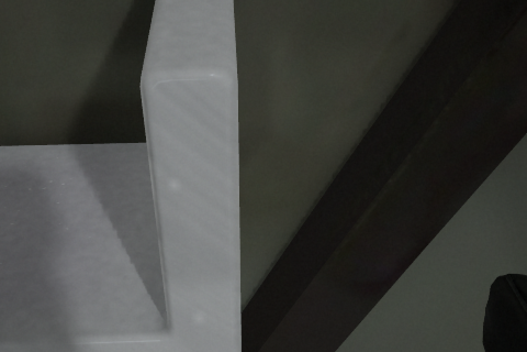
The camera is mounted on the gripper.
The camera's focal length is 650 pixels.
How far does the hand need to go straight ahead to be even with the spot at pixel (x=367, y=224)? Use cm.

7 centimeters.

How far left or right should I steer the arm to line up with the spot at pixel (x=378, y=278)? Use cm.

Right 5 centimeters.

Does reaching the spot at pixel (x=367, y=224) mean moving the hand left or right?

Right.

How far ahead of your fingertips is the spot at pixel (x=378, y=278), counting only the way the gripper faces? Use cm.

7 centimeters.

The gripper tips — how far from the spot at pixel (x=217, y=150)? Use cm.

3 centimeters.

